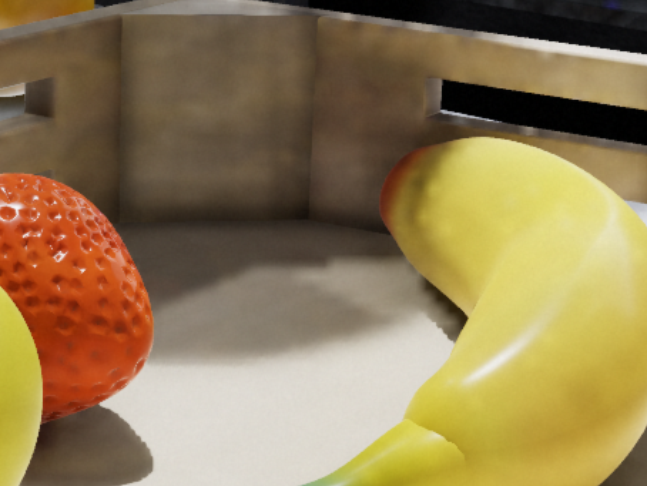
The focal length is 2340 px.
The range from the camera to the yellow banana seen at (x=576, y=260) is 38cm.
The direct distance between point (x=379, y=424) and the yellow banana seen at (x=576, y=260) works out to 5cm.
Point (x=596, y=77) has a depth from the camera of 50cm.
Seen from the camera, point (x=190, y=57) lies at a depth of 52cm.
The real-world distance between point (x=190, y=57) and point (x=237, y=317) is approximately 8cm.
The distance between the camera and point (x=441, y=328) comes out to 46cm.
Point (x=379, y=424) sits 41cm from the camera.
